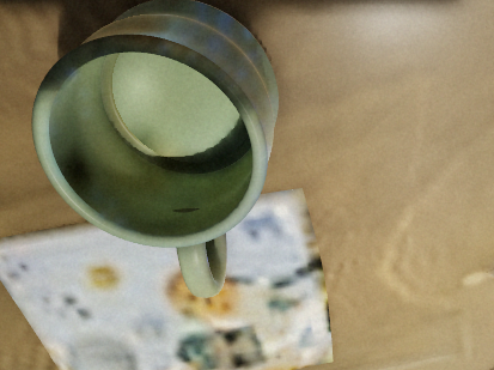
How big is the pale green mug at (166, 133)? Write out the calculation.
Actual span ≈ 12.2 cm
Edge pixels: (100, 229), (242, 25)
Span in pixels = √((242 - 100)² + (229 - 25)²) = 249 px
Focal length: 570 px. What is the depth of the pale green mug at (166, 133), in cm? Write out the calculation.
Distance from the camera = focal length · actual span / span in pixels = 570 · 12.2 / 249 = 27.9 cm
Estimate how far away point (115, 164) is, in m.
0.302
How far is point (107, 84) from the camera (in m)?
0.303
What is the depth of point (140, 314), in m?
0.409
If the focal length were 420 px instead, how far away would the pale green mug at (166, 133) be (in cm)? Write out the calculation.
Distance from the camera = focal length · actual span / span in pixels = 420 · 12.2 / 249 = 20.6 cm
